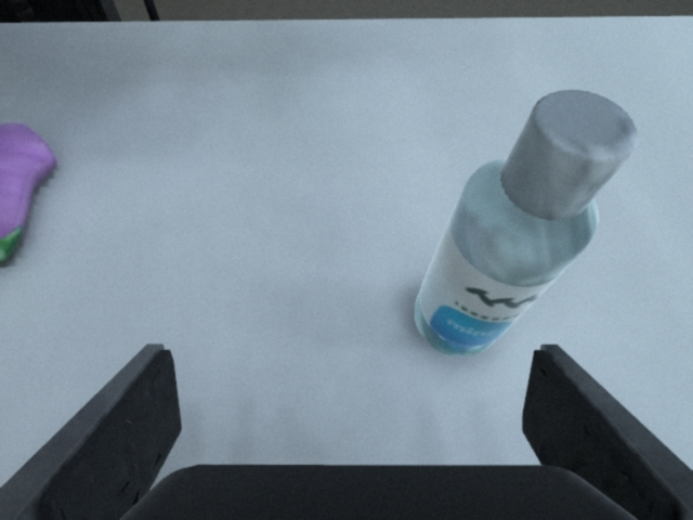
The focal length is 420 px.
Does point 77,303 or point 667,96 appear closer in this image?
point 77,303

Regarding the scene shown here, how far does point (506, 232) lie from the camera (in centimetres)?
11.7

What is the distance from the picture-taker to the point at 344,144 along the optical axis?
0.258m

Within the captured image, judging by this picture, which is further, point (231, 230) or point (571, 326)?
point (231, 230)

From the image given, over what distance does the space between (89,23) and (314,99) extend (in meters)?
0.188

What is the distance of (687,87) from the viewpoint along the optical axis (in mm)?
301

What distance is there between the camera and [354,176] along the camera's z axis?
24.5 centimetres

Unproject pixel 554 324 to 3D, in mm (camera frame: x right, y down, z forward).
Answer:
(99, 31, 201)

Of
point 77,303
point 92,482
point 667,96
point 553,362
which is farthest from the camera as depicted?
point 667,96

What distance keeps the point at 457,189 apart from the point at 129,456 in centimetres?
20.8

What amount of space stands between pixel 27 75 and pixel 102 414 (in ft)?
0.998

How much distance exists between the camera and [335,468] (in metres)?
0.022

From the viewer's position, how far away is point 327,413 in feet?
0.578

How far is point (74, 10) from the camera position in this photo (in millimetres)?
403

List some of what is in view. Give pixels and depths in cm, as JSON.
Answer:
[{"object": "clear small bottle", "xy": [461, 308], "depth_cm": 15.4}]

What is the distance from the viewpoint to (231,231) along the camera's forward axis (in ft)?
0.729

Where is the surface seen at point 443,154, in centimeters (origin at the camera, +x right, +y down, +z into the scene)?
(5.9, -6.4, 25.7)

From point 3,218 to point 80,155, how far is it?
0.063 m
